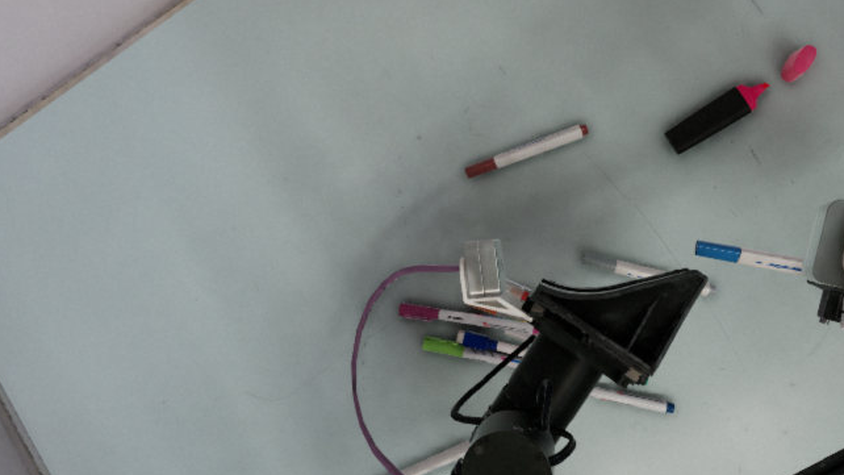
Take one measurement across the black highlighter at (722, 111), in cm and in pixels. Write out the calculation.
True span ≈ 10.1 cm
Endpoints: (670, 144), (767, 84)
Span in the image = √((767 - 670)² + (144 - 84)²) = 114 px
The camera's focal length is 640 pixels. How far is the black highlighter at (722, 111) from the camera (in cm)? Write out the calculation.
Depth = focal length × true span / span in the image = 640 × 10.1 / 114 = 56.7 cm
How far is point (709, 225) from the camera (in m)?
0.596
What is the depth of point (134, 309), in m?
0.678
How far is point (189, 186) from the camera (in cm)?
66.7
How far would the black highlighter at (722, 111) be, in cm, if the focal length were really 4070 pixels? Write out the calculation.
Depth = focal length × true span / span in the image = 4070 × 10.1 / 114 = 360.6 cm
